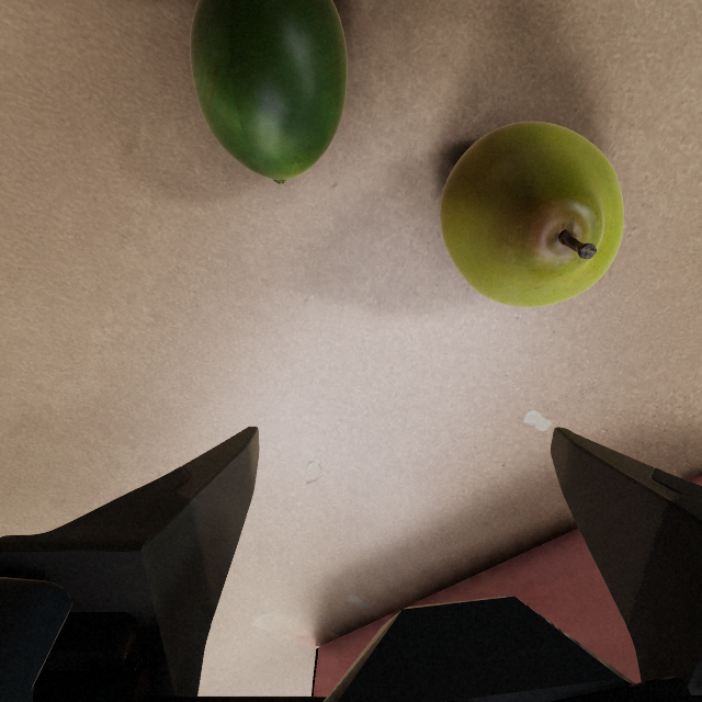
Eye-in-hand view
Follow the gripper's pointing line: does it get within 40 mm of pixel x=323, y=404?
no
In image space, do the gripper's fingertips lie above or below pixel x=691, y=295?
below
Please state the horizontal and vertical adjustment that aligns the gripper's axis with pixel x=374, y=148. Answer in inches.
left: 0.2 in / up: 2.1 in
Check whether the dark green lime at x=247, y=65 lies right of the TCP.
no
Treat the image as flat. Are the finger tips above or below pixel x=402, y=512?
above
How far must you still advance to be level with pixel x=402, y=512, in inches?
5.8 in
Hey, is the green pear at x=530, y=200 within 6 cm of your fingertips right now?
no
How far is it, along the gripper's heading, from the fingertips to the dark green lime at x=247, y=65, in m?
0.088 m
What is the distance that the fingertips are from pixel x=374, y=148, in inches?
6.1 in
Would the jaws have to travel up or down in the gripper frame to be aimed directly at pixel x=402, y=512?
down
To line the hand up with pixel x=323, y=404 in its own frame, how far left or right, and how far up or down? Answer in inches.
left: 1.2 in / down: 3.4 in
